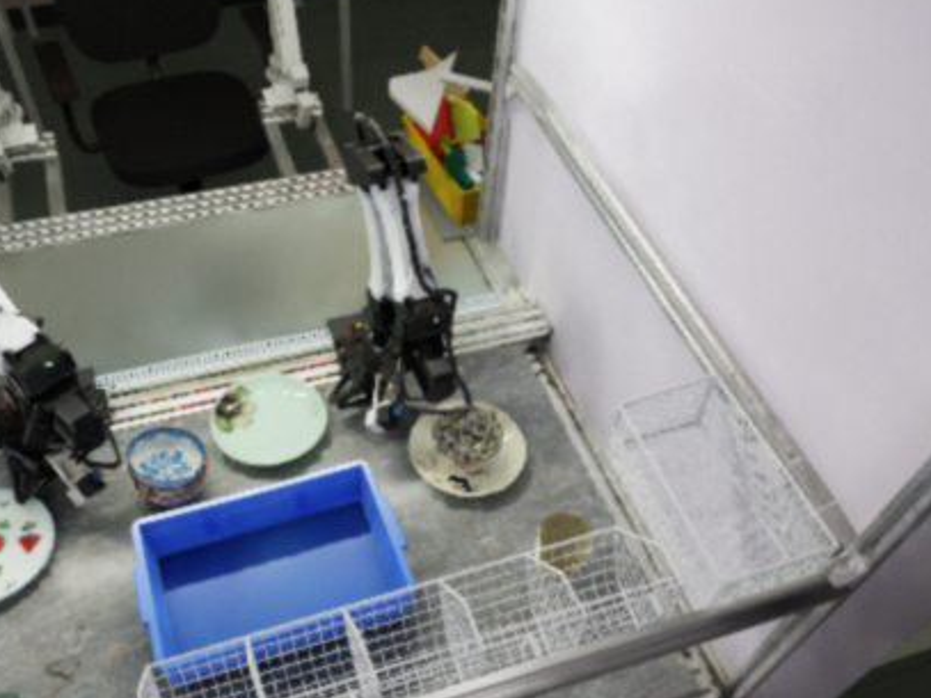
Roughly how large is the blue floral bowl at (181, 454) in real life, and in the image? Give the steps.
True size ≈ 11.7 cm
Edge pixels: (126, 457), (205, 457)
Size in the image = 205 - 126 = 79 px
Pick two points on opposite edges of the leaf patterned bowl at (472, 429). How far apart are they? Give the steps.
True size ≈ 11.4 cm
Edge pixels: (437, 446), (503, 432)
Size in the image = √((503 - 437)² + (446 - 432)²) = 67 px
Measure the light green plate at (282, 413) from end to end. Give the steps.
True size ≈ 19.9 cm
Edge pixels: (210, 419), (327, 419)
Size in the image = 327 - 210 = 117 px
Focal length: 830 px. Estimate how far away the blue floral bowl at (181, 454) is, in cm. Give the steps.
Distance from the camera = focal length × true size / size in the image = 830 × 11.7 / 79 = 122.9 cm
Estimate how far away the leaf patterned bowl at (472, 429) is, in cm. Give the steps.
Distance from the camera = focal length × true size / size in the image = 830 × 11.4 / 67 = 141.2 cm
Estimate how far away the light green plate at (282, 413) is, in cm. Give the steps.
Distance from the camera = focal length × true size / size in the image = 830 × 19.9 / 117 = 141.2 cm
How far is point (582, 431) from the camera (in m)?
1.526
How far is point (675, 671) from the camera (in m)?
1.212
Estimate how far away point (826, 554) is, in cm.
90.9
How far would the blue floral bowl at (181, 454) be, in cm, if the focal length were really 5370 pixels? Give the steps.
Distance from the camera = focal length × true size / size in the image = 5370 × 11.7 / 79 = 795.3 cm
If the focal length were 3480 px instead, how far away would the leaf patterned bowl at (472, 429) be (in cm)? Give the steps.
Distance from the camera = focal length × true size / size in the image = 3480 × 11.4 / 67 = 592.1 cm
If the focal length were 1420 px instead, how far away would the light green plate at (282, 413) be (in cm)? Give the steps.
Distance from the camera = focal length × true size / size in the image = 1420 × 19.9 / 117 = 241.5 cm
